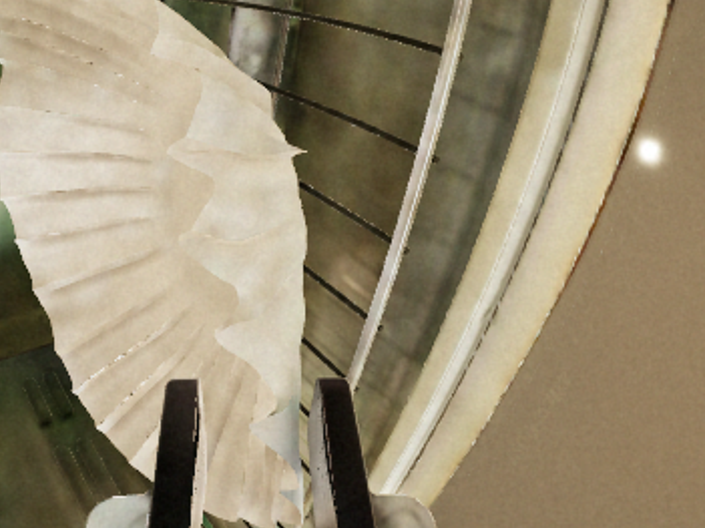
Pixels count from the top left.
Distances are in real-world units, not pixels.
Straight-line distance, the point at column 294, row 362 to the point at column 107, row 105: 11.5 cm.
Straight-line distance, the point at column 101, row 39 to the point at column 354, row 496: 13.5 cm.
Straight-line distance, the point at column 181, row 169 to the point at column 523, row 209: 10.8 cm.
Comparing the point at column 101, row 39 and the point at column 354, row 496, the smaller distance from the camera belongs to the point at column 354, row 496.
In camera coordinates, the point at column 181, row 169 has a depth of 16.2 cm.
The point at column 93, row 215 lies at roughly 17.3 cm from the camera.
